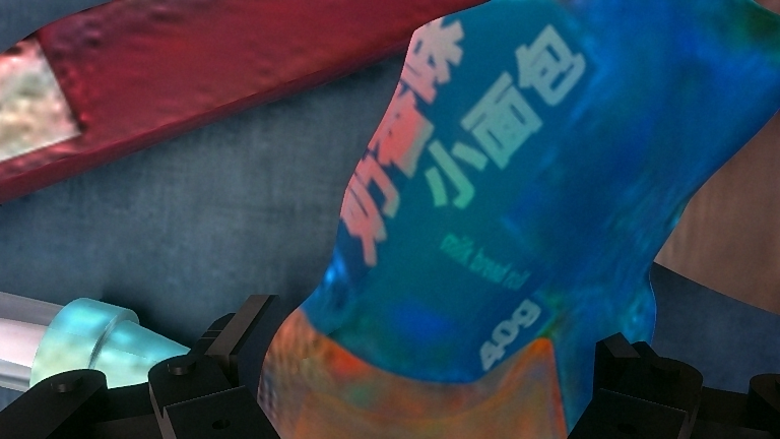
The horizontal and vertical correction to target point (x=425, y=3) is 0 inches right and 3 inches up.
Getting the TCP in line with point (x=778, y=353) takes 4 inches right and 0 inches down.
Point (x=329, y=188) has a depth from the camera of 7 inches.
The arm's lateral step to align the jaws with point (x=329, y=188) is 1 inch left.
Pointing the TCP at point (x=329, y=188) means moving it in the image up.
